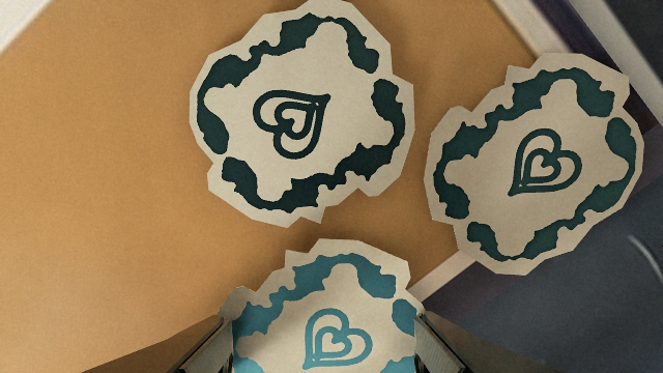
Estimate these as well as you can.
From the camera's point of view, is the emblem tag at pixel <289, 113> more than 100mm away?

Yes

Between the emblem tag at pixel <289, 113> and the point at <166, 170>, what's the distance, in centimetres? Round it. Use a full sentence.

Between the emblem tag at pixel <289, 113> and the point at <166, 170>, the distance is 4cm.

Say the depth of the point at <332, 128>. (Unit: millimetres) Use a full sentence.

Along the camera's viewing axis, the point at <332, 128> is 182mm out.

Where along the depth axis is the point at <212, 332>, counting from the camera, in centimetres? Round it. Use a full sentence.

The depth of the point at <212, 332> is 17cm.

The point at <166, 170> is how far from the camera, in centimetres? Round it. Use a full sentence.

The distance from the camera to the point at <166, 170> is 19cm.

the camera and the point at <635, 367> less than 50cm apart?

Yes

